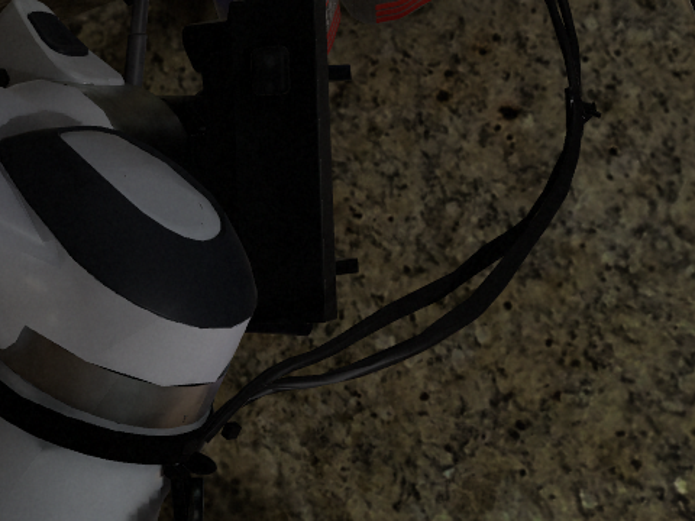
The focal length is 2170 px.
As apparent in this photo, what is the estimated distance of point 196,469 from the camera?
80.4cm

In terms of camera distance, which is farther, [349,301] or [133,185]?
[349,301]

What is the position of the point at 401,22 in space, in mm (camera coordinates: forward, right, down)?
(1351, 34, -148)

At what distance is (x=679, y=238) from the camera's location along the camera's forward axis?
131.9 centimetres

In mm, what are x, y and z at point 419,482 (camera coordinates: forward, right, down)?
(1295, 43, 133)

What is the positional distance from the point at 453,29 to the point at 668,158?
155 millimetres

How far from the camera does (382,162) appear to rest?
133.4 centimetres

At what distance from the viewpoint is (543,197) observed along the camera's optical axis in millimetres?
921

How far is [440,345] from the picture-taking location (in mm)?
1311

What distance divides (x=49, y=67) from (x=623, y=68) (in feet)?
1.75

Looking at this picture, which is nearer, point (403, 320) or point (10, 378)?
point (10, 378)

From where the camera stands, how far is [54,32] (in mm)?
920

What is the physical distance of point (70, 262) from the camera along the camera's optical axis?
755 mm

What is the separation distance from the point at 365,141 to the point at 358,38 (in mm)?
66

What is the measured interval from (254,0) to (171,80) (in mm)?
477

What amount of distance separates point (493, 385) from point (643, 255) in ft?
0.40

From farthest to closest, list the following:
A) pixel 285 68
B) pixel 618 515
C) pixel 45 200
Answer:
pixel 618 515, pixel 285 68, pixel 45 200

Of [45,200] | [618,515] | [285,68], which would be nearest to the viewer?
[45,200]

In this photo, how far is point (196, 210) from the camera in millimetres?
792

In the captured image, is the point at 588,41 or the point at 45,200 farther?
the point at 588,41

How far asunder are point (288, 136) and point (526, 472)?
47.2 cm

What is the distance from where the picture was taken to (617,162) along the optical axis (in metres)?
1.33

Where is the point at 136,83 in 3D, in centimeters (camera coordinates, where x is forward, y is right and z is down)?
(93.1, -9.1, -7.6)
